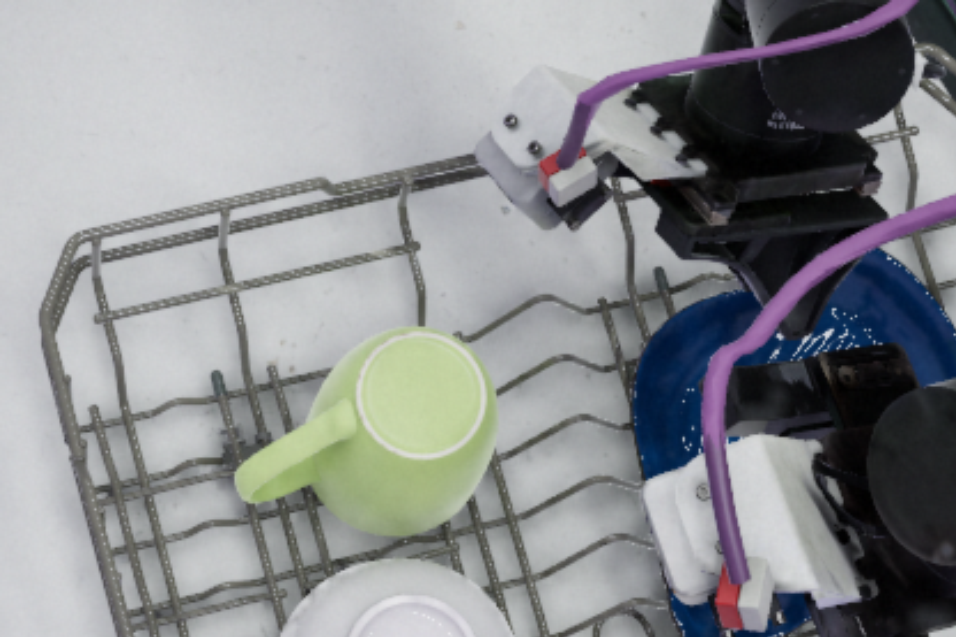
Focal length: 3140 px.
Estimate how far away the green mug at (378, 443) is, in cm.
146.0
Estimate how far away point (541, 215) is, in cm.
121.8
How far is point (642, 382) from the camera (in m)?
1.415
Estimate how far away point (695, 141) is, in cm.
124.0
